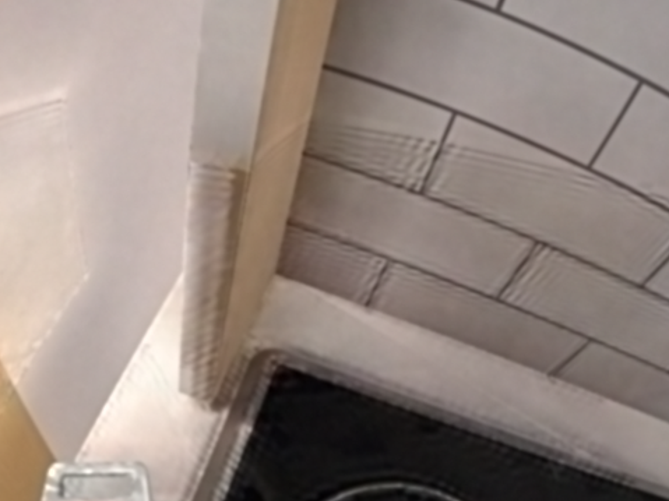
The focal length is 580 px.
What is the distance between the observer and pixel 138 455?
0.192 meters

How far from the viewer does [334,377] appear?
0.745 feet

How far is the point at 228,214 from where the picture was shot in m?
0.138

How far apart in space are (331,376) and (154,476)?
8.0cm

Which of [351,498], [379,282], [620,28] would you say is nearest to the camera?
[620,28]

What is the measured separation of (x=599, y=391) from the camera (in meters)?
0.264

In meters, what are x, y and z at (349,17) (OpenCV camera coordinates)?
(0.006, -0.072, 0.170)

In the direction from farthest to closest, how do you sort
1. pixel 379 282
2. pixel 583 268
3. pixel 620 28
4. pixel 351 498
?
pixel 379 282 → pixel 583 268 → pixel 351 498 → pixel 620 28

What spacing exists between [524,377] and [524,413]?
0.064 feet

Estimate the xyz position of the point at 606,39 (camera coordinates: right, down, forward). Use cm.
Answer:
(8.2, -6.3, 15.3)

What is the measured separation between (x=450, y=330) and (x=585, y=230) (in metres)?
0.084

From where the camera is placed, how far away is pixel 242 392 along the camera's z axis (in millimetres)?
217

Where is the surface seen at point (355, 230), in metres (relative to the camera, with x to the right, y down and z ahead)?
(0.008, -0.008, 0.233)

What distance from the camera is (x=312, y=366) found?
0.747ft

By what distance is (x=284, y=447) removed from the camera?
7.96 inches

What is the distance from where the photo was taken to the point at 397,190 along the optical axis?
0.213 m

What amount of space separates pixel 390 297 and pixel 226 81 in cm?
16.1

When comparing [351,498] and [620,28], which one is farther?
[351,498]

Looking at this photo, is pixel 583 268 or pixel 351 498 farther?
pixel 583 268

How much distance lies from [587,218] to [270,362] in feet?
0.438

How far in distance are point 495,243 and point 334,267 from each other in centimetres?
7.1

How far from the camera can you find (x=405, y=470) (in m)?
0.208
